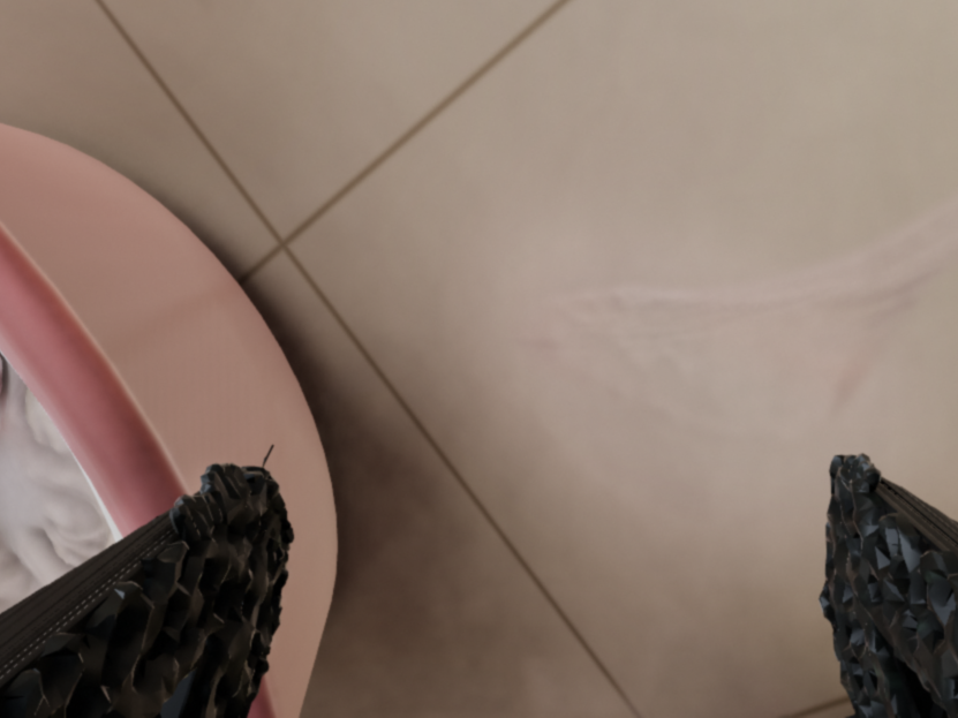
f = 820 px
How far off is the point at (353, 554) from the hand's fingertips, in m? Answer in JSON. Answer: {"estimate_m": 0.357}
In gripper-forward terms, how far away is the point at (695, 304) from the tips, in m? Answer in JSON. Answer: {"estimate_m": 0.203}
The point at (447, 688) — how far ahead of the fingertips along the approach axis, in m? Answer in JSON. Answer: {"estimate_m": 0.202}
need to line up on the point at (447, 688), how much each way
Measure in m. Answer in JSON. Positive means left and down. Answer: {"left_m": 0.061, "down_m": 0.318}
